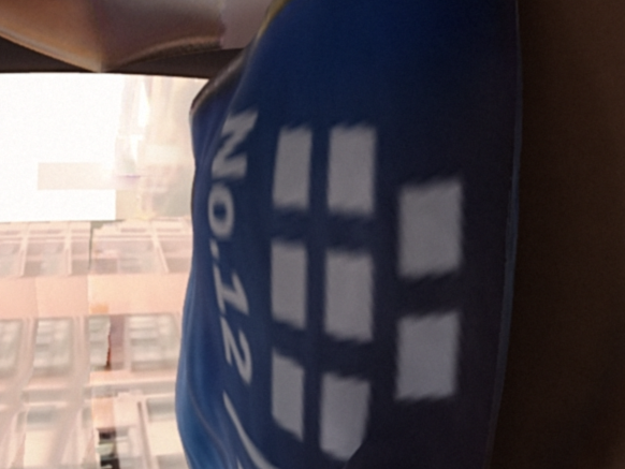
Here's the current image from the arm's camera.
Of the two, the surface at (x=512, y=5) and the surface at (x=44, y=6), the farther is the surface at (x=44, y=6).
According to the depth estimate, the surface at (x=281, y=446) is 12 centimetres from the camera.
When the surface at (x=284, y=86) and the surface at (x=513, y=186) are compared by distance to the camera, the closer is the surface at (x=513, y=186).
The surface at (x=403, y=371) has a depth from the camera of 10 centimetres.
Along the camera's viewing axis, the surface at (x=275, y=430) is 12 centimetres out.
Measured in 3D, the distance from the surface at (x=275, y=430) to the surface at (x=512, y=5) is 12 centimetres.
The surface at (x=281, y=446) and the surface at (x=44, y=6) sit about 23 centimetres from each other.
